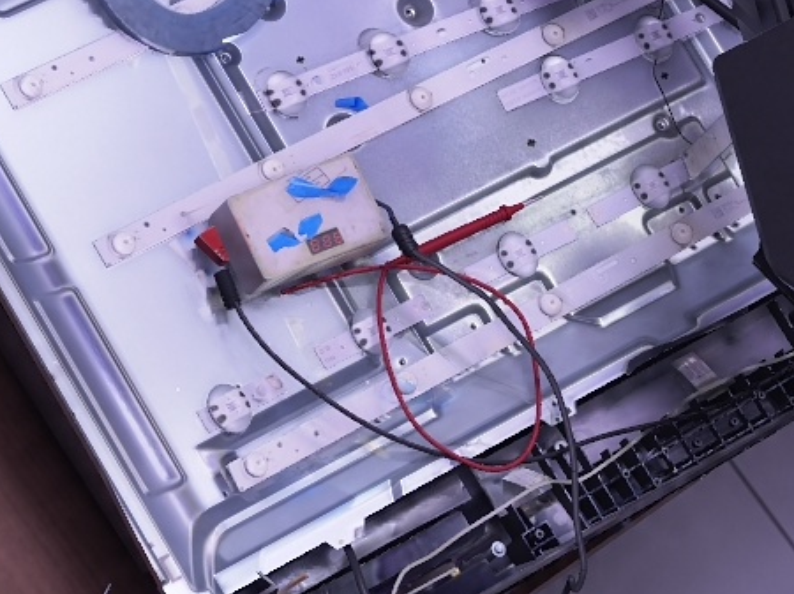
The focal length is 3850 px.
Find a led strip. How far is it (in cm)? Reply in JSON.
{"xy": [655, 36], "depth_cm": 239.4}
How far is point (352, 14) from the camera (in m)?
2.329
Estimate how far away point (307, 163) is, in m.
2.279
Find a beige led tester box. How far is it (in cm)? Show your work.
Location: (256, 208)
Opposite edges: (217, 266), (384, 203)
Size in the image = √((384 − 217)² + (266 − 203)²) = 178 px
Physical size ≈ 10.8 cm
Depth = focal length × physical size / size in the image = 3850 × 10.8 / 178 = 233.6 cm
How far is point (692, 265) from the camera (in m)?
2.344
